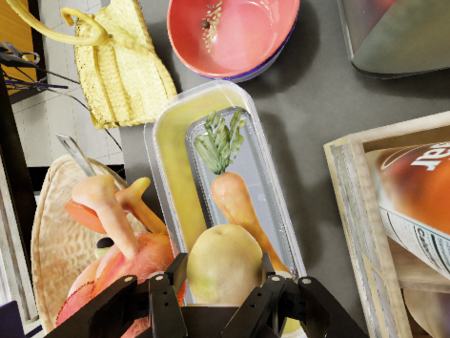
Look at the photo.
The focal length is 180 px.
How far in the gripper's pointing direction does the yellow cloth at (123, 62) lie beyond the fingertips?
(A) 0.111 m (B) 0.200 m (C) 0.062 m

C

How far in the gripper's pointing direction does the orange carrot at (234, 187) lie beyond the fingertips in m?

0.010 m.

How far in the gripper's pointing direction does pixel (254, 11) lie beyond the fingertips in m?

0.022 m.

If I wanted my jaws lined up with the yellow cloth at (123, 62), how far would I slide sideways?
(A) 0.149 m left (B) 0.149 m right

A

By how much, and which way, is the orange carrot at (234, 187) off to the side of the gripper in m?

0.009 m right.

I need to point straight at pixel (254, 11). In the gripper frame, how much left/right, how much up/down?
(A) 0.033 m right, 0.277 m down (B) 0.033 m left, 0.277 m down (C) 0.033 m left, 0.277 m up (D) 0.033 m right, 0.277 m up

D

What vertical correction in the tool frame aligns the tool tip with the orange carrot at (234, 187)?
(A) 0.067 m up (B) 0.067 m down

A

